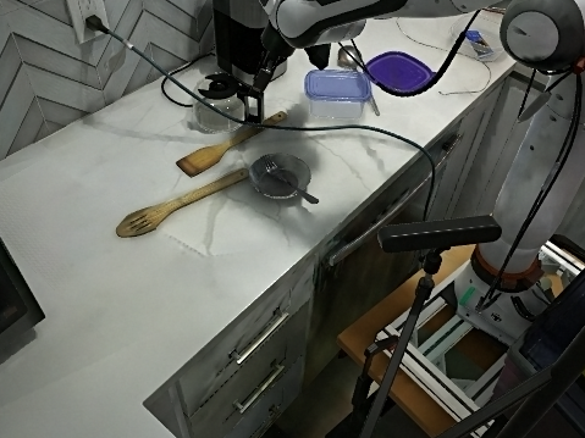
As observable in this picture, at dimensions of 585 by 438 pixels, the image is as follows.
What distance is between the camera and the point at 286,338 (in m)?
1.334

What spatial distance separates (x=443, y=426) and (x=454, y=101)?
0.803 metres

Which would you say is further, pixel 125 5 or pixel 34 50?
pixel 125 5

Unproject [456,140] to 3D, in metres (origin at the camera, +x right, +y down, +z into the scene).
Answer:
(0.438, -0.209, 1.471)

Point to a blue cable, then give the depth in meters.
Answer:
[114,61], 1.227 meters

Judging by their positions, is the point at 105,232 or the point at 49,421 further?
the point at 105,232

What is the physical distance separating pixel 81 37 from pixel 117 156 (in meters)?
0.257

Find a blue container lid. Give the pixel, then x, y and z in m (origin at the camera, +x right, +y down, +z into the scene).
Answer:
(346, 82), at (0.131, -0.332, 1.346)

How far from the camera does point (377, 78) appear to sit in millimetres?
1473

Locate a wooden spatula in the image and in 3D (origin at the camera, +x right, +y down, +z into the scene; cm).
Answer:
[192, 168], at (-21.6, -10.8, 122.0)

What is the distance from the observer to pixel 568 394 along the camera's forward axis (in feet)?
2.976

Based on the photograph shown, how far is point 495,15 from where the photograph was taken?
1727 millimetres

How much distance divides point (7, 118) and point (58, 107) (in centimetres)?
11.1

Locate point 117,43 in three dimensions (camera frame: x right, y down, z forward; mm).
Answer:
(-393, -397, 1279)

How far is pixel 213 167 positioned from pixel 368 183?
0.342 metres

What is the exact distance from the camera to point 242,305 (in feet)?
3.309

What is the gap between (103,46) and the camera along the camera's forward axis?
4.112 ft

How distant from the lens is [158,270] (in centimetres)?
105.2

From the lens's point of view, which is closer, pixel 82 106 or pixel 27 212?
pixel 27 212

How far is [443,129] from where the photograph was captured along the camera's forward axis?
136.3 cm
